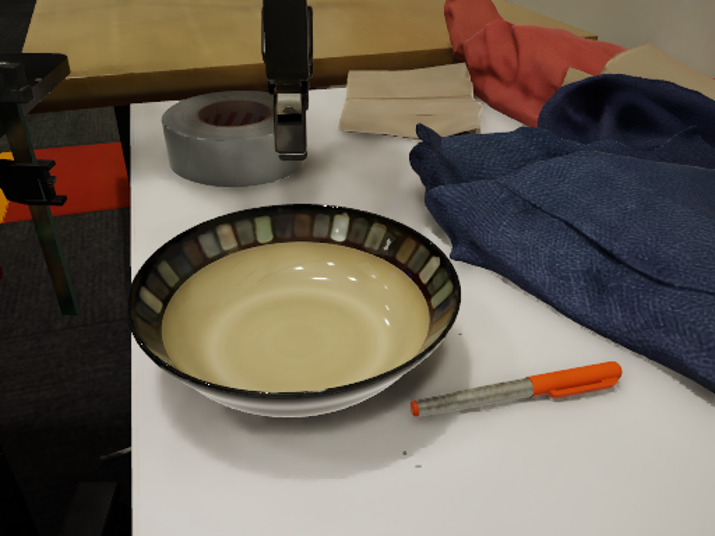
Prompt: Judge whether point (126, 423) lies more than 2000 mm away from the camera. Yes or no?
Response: no

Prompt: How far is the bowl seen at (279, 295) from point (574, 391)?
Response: Measured in 3D, the distance from the bowl seen at (279, 295) to point (574, 391) is 209 mm.

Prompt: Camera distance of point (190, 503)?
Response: Measured from the camera, point (190, 503) is 331 mm away.

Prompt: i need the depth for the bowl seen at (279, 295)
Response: In this image, the depth of the bowl seen at (279, 295) is roughly 462 mm.

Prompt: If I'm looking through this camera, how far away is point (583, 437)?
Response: Relative to the camera, point (583, 437) sits at a depth of 373 mm.

